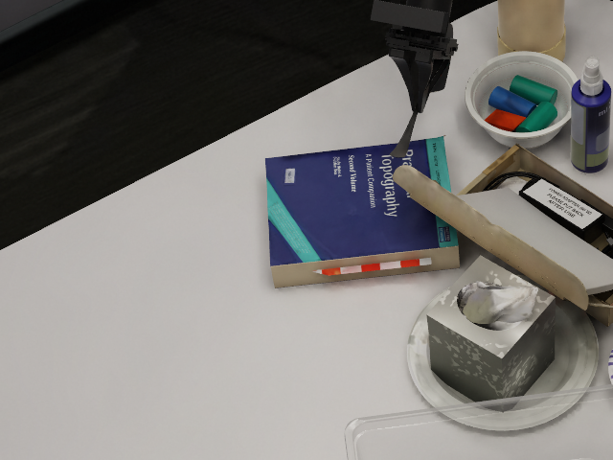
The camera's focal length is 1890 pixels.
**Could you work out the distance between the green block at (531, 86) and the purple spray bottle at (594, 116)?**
0.5 ft

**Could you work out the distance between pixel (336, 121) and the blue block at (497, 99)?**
0.7 ft

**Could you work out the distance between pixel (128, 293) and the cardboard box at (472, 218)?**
1.6 ft

